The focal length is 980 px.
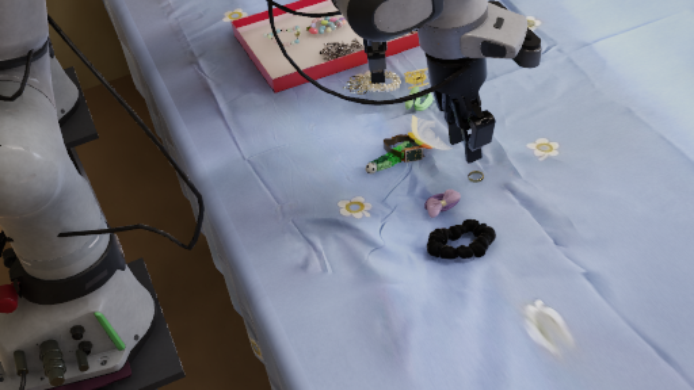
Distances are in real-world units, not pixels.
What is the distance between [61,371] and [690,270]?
2.565 feet

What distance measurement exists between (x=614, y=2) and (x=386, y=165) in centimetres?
55.6

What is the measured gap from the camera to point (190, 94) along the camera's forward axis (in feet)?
5.36

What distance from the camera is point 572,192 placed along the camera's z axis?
136.0 centimetres

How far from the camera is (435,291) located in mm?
1241

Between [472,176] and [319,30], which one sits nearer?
[472,176]

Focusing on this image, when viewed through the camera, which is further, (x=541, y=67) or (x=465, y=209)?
(x=541, y=67)

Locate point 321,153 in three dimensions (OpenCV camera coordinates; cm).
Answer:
(-3.8, -6.3, 147.7)

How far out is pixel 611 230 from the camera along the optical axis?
51.00 inches

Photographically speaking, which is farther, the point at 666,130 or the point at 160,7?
the point at 160,7

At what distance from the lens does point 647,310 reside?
118.5cm

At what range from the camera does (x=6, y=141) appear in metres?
0.97

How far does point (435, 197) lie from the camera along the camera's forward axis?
4.490 ft

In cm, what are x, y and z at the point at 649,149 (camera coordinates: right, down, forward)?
(43.4, -6.5, 139.9)

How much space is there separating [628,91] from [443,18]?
1.587 feet

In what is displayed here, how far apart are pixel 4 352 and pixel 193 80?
62.7cm

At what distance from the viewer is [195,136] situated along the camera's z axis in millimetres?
1548
